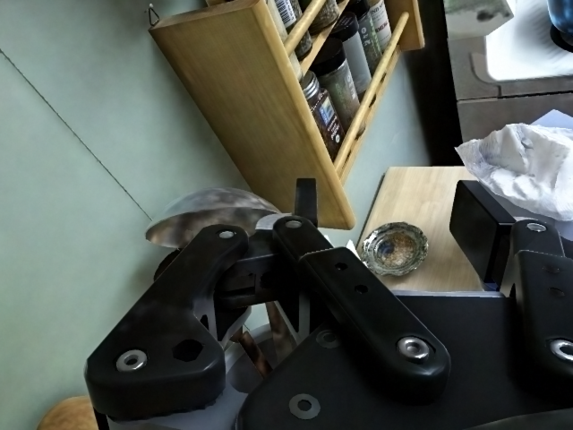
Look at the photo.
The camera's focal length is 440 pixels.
What depth does the camera see the tissue at <534, 179> at? A rough figure will do.
=> 45 cm
closer one? the spot at pixel <93, 284> / the dish at <389, 253>
=> The spot at pixel <93, 284>
Find which of the spot at pixel <66, 393> and the wooden spice shelf at <276, 116> lies farther from the camera.
=> The wooden spice shelf at <276, 116>
How far does the camera sit from the spot at pixel <107, 133>? A rough figure will do.
=> 31 cm
The dish at <389, 253> is how far from the spot at pixel <11, 386>? A rough figure will do.
=> 49 cm
